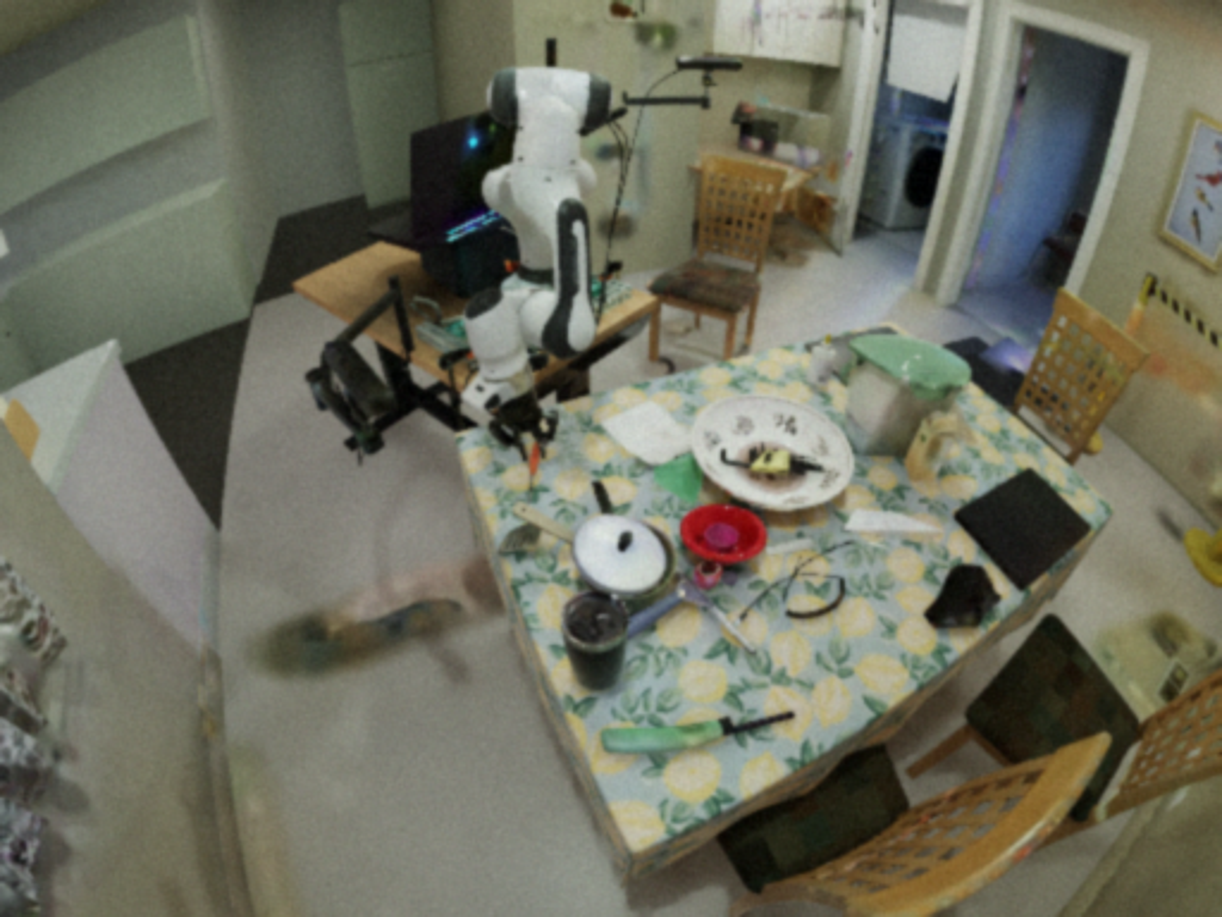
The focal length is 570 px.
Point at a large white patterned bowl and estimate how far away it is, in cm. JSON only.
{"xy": [736, 414], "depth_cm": 120.4}
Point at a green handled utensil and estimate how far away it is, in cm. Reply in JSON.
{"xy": [683, 734], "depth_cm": 72.4}
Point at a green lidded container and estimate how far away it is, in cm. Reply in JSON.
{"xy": [917, 368], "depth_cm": 101.0}
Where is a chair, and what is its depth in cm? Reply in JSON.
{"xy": [815, 837], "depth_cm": 84.9}
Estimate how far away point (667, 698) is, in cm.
78.7
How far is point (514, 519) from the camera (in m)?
1.042
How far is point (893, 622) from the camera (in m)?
0.867
